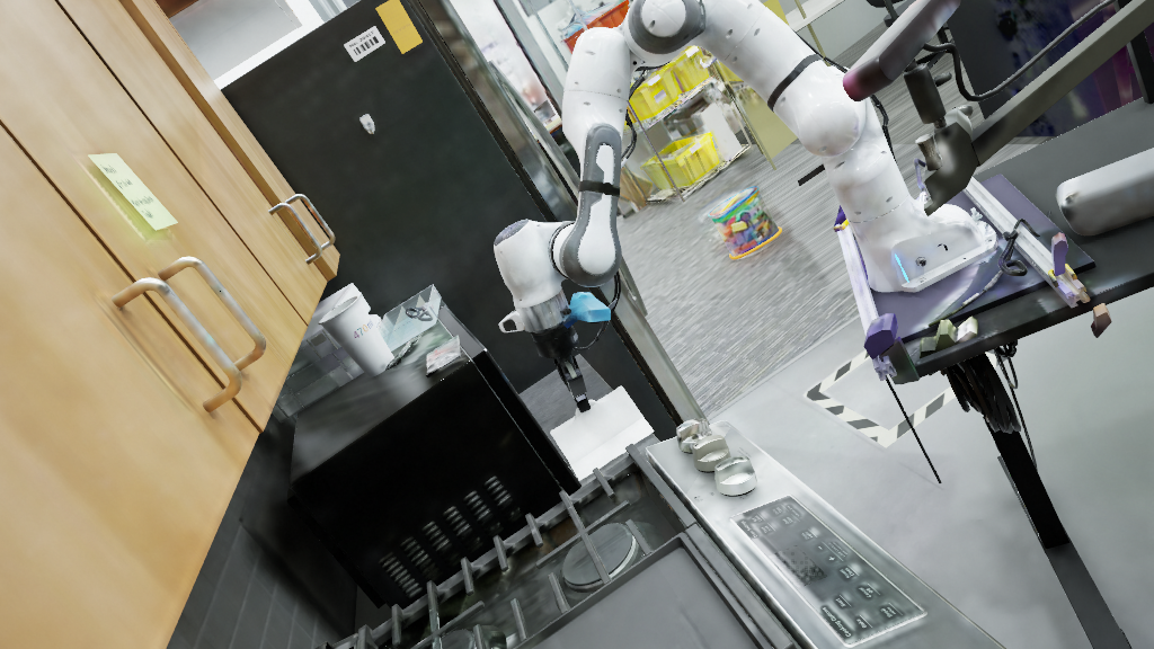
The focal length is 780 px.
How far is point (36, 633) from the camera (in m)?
0.303
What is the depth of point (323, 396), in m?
1.485
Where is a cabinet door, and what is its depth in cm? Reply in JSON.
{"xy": [116, 46], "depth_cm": 99.2}
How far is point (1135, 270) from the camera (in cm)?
109.7
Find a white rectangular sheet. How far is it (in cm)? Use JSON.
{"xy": [618, 418], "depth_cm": 141.8}
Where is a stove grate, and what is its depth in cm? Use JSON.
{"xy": [444, 590], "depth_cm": 111.0}
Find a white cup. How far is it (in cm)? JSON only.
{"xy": [356, 337], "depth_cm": 137.8}
